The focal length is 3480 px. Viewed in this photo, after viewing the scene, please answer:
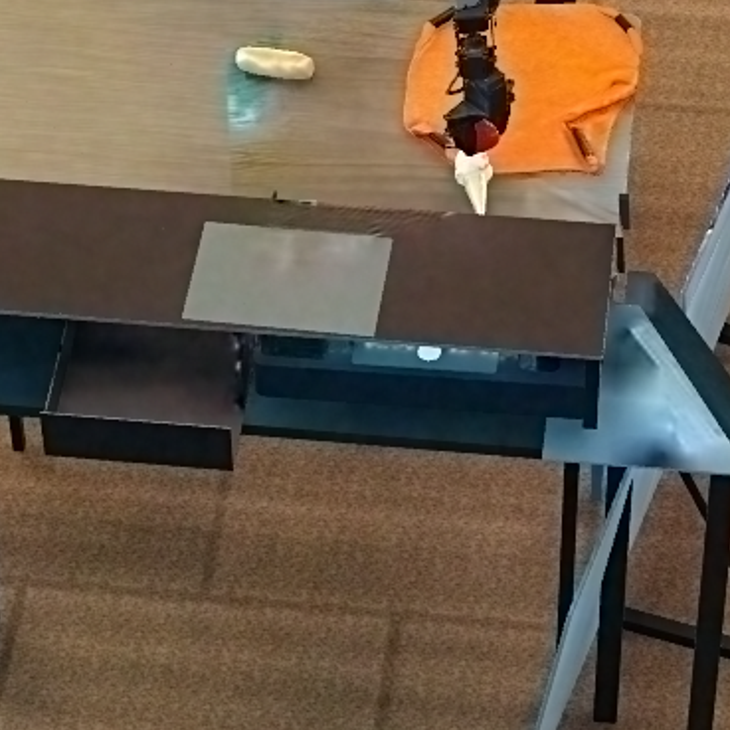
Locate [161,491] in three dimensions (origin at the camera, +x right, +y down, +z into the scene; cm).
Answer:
(-27.6, 17.2, 471.6)

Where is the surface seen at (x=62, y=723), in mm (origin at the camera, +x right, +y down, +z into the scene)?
(-389, 460, 4457)

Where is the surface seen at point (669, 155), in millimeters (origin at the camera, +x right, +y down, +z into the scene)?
(449, -309, 5137)

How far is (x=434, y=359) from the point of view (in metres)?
3.805

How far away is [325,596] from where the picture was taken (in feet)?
15.058

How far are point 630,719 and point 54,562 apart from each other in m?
0.799

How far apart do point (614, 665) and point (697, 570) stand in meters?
0.306

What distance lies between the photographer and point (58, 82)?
415.3 centimetres

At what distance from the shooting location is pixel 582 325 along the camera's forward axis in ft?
12.287

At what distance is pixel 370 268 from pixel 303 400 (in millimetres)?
168

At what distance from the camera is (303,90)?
4137 mm

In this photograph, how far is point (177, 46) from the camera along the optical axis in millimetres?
4192

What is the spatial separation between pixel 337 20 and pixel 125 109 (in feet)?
0.958

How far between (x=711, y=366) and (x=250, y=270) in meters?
0.525

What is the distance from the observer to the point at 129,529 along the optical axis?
467.2 cm

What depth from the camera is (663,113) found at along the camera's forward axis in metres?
5.196

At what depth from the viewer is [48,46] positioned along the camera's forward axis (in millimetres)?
4195
